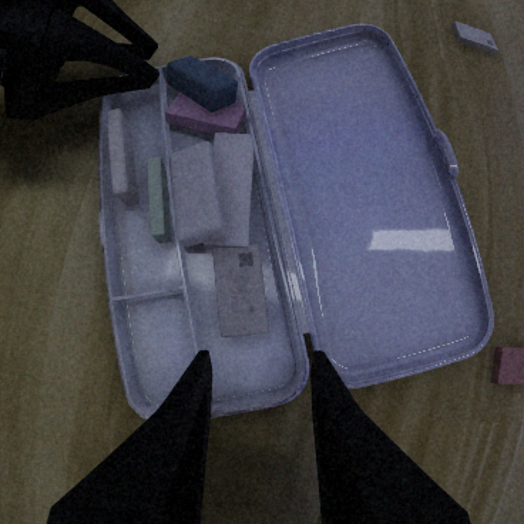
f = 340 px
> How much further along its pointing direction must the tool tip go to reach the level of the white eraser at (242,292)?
0.05 m
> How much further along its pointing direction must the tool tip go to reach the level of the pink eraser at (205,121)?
0.11 m
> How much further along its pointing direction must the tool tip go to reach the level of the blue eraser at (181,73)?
0.12 m
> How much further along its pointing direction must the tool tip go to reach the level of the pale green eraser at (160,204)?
0.07 m
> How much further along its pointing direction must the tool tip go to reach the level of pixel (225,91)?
0.11 m
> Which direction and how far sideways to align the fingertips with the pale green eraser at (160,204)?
left by 0.05 m
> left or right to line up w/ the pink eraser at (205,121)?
left
